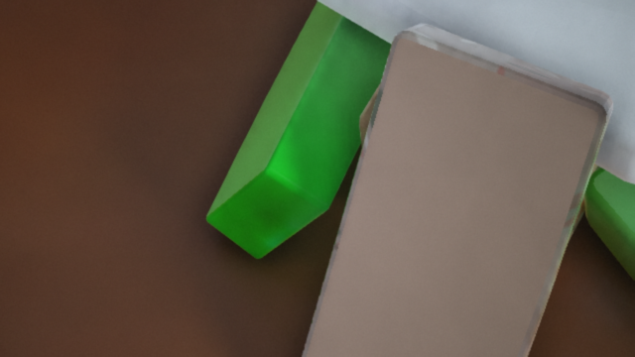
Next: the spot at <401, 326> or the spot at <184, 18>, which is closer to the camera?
spot at <401, 326>
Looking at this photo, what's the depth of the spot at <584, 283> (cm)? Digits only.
48.2
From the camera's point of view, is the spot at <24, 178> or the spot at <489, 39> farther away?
spot at <24, 178>
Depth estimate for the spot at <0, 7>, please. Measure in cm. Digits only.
53.6
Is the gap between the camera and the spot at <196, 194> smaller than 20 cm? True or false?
false
